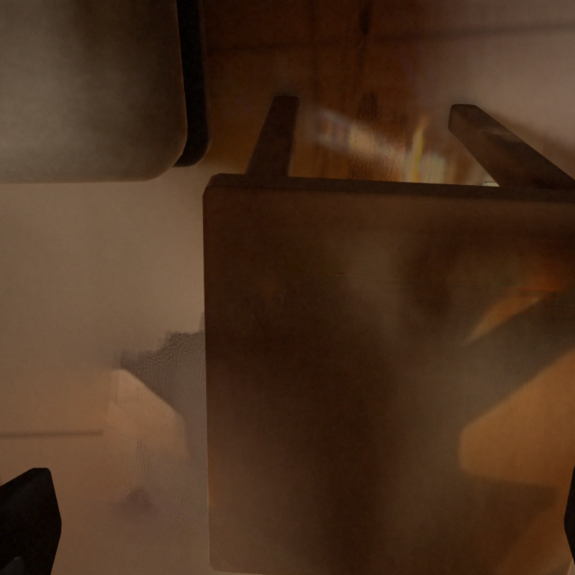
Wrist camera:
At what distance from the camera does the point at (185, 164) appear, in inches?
22.6 inches
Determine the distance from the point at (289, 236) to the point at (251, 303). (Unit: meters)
0.042 meters
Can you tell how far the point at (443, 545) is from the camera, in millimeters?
401 millimeters
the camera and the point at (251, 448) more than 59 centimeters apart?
no
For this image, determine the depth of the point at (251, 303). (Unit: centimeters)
33.8 centimeters
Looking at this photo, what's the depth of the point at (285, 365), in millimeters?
352 millimeters
